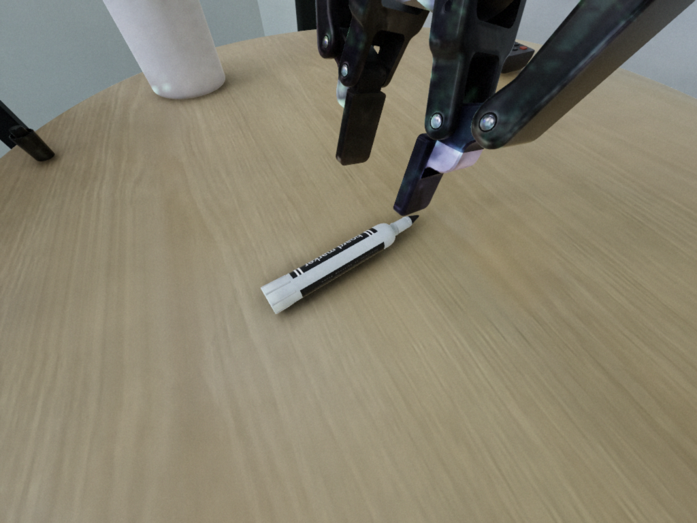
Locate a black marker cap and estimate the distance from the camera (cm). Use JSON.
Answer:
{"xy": [39, 153], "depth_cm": 24.5}

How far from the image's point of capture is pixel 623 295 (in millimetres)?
164

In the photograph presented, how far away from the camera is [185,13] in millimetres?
273

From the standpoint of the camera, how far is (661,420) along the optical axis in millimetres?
125

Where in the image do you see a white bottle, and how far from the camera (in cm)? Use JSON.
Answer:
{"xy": [180, 25], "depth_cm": 27.5}

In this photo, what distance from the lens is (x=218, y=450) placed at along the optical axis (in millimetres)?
121

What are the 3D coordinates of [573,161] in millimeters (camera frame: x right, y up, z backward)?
(210, 94, -243)

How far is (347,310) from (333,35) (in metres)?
0.14

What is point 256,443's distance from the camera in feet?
0.40

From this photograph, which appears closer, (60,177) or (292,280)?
(292,280)

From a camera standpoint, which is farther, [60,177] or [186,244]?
[60,177]

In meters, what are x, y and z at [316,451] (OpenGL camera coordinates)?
(-0.015, -0.087, -0.120)

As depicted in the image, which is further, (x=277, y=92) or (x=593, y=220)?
(x=277, y=92)

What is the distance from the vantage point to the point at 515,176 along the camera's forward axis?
231 mm

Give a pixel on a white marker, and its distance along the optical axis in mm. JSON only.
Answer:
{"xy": [382, 233], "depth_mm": 172}

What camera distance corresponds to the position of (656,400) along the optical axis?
13.0 centimetres

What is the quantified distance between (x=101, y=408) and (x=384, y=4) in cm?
22.4

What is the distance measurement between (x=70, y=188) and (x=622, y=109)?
57.0cm

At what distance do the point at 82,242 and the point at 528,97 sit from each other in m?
0.28

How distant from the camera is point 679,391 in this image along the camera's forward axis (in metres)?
0.13
